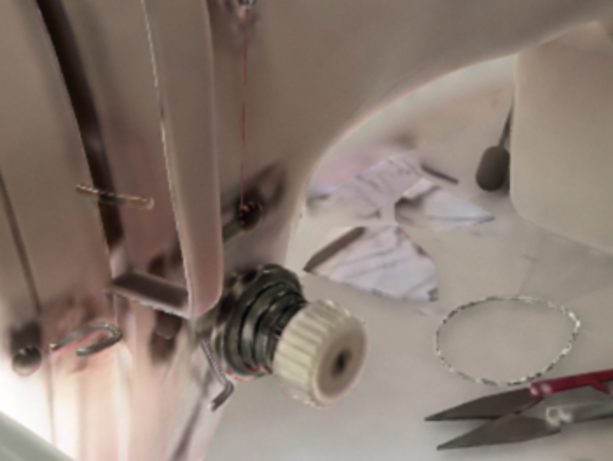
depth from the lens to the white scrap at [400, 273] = 17.5 in
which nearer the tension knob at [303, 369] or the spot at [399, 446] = the tension knob at [303, 369]
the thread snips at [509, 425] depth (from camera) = 14.1 in
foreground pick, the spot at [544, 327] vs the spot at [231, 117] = the spot at [231, 117]
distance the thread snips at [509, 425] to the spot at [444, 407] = 1.0 in
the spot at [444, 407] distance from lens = 14.6 in
